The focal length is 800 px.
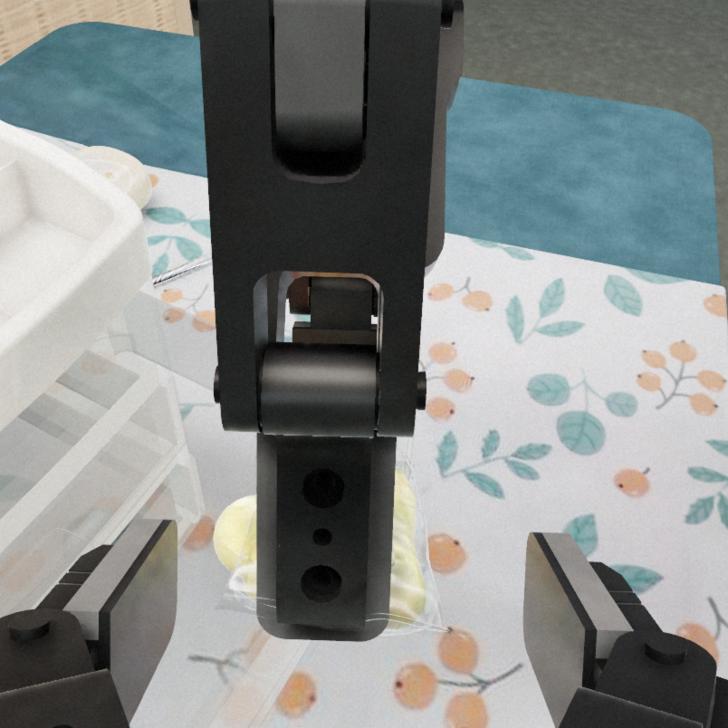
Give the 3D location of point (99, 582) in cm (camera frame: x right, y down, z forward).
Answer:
(-3.9, 3.2, 12.1)

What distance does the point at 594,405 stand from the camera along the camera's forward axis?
0.53 meters

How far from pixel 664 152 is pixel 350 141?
2.426 ft

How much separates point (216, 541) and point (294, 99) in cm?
9.4

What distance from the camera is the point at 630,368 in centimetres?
55.7

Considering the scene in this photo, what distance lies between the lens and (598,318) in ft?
1.93

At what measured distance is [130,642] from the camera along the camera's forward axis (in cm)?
12.3

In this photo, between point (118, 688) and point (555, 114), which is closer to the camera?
point (118, 688)

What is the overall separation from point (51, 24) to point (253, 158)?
1.40 m

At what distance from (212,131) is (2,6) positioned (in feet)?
4.36

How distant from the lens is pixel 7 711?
8.1 centimetres

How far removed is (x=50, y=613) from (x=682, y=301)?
0.57 meters

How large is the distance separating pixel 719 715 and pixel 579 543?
0.38 meters

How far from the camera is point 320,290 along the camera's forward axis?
0.18 metres

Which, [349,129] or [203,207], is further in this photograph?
[203,207]

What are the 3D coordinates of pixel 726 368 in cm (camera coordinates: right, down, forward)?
(25.1, 0.2, 55.9)

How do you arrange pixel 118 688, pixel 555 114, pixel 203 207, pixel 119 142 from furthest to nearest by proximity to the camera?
pixel 555 114
pixel 119 142
pixel 203 207
pixel 118 688

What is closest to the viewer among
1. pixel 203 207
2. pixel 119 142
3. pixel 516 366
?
pixel 516 366

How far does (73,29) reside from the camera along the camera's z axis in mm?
893

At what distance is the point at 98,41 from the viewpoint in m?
0.87

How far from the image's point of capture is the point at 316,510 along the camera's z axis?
124mm

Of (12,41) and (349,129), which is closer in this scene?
(349,129)

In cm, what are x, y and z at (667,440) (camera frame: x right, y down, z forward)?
(19.3, 4.7, 51.7)
